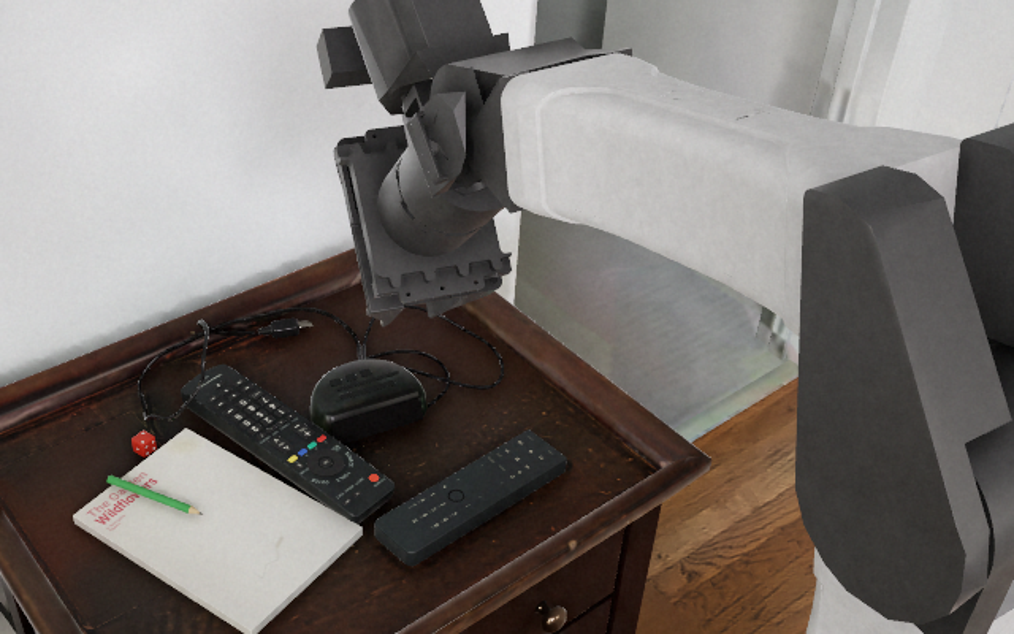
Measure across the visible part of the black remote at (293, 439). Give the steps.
Real size ≈ 5.2 cm
Edge pixels: (273, 468), (308, 420)
Size in the image = sqrt((308 - 273)^2 + (468 - 420)^2) = 59 px
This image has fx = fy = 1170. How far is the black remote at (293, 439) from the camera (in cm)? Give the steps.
Distance from the camera = focal length * real size / size in the image = 1170 * 5.2 / 59 = 103.1 cm
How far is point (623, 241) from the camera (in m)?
2.452
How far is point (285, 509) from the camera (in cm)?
93.3
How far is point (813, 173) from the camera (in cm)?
33.9
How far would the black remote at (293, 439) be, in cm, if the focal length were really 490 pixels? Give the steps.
Distance from the camera = focal length * real size / size in the image = 490 * 5.2 / 59 = 43.2 cm
